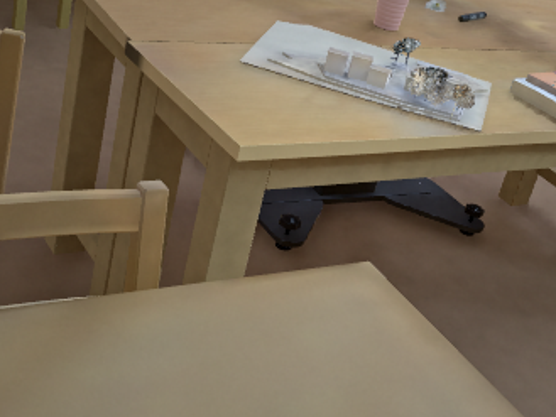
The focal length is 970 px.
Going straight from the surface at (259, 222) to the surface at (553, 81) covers 1.04 m.
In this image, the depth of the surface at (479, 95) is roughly 2.14 m.
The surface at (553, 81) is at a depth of 2.19 m.
